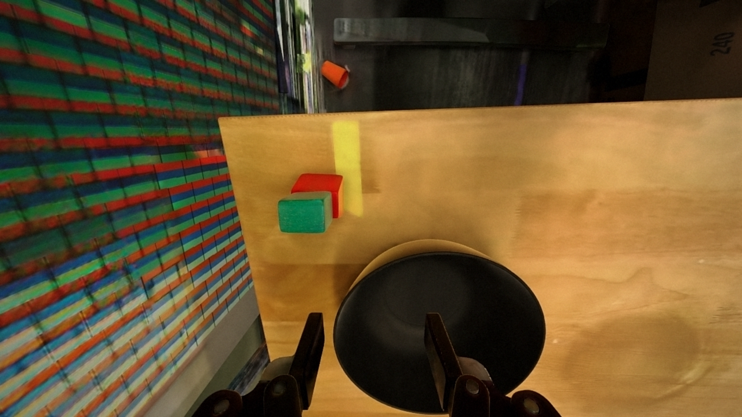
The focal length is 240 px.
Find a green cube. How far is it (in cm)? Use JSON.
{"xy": [293, 209], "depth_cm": 16.9}
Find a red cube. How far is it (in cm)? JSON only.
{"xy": [303, 180], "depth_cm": 21.3}
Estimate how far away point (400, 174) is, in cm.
22.4
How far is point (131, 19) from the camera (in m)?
0.33
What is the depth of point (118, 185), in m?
0.33
